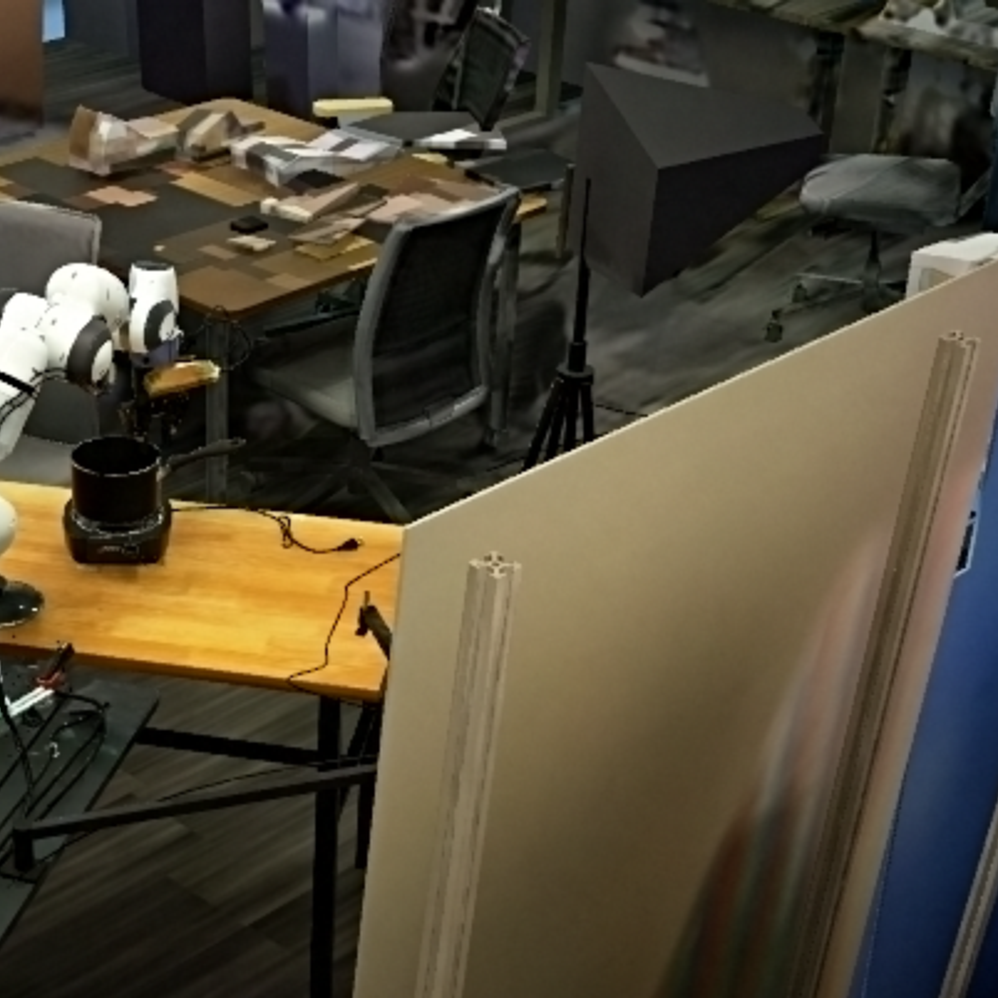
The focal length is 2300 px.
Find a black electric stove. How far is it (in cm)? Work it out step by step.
Pixel: (95, 537)
Endpoints: (64, 536), (171, 527)
Size in the image = √((171 − 64)² + (536 − 527)²) = 107 px
Physical size ≈ 19.3 cm
Depth = focal length × physical size ÷ size in the image = 2300 × 19.3 ÷ 107 = 414.9 cm
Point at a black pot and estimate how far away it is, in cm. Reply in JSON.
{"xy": [105, 470], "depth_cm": 424.5}
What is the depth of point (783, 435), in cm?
272.6
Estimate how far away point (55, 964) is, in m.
4.330
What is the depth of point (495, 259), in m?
5.564
